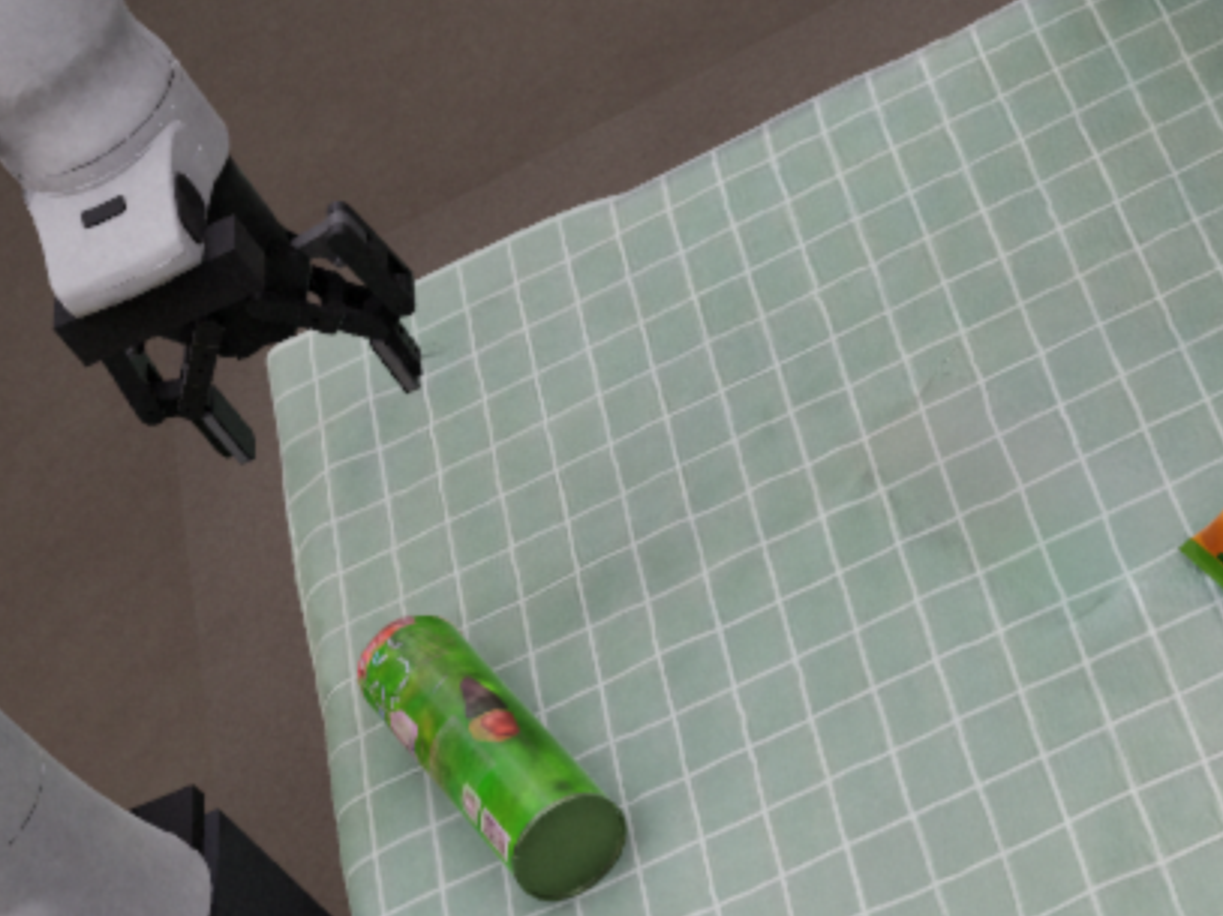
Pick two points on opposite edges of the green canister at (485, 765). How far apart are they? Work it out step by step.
Actual size ≈ 6.4 cm
Edges: (450, 798), (537, 719)
Size in pixels = √((537 - 450)² + (798 - 719)²) = 118 px
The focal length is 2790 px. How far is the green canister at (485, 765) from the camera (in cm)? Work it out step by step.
Depth = focal length × actual size / size in pixels = 2790 × 6.4 / 118 = 151.3 cm
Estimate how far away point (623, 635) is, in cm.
164.4
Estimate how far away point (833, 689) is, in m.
1.558
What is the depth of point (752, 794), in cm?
153.5
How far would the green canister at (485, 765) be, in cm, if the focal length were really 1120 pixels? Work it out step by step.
Depth = focal length × actual size / size in pixels = 1120 × 6.4 / 118 = 60.7 cm
